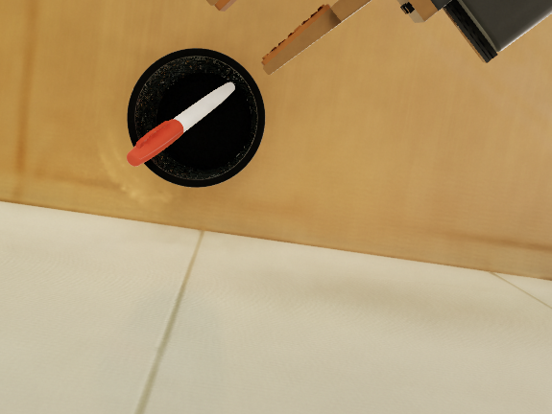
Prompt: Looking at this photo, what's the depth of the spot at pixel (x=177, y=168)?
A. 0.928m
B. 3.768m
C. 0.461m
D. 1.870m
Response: C

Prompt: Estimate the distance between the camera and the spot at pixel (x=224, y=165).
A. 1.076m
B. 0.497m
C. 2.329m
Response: B

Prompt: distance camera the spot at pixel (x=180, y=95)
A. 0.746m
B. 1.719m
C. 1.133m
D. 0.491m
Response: D

